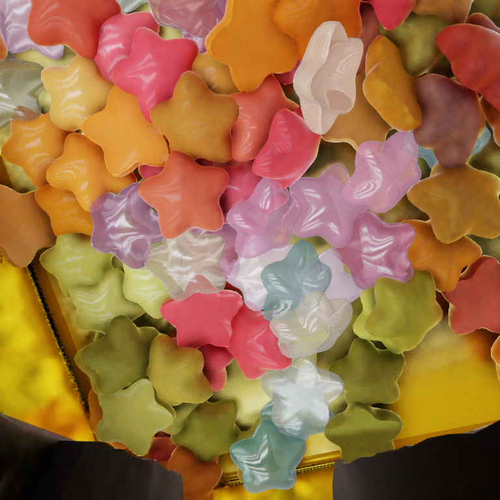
The lateral move that lines the hand up with the surface at (403, 88) is 1 inch right.
Measured left/right from the fingertips, the surface at (134, 90) sits 1 inch left.
The left-right offset of the surface at (16, 344) with respect to the end effector is 2 inches left.
The gripper's remaining advance to be level with the jelly star at (318, 389) is 1 inch.
For alignment with the jelly star at (318, 389), the direction of travel is right.
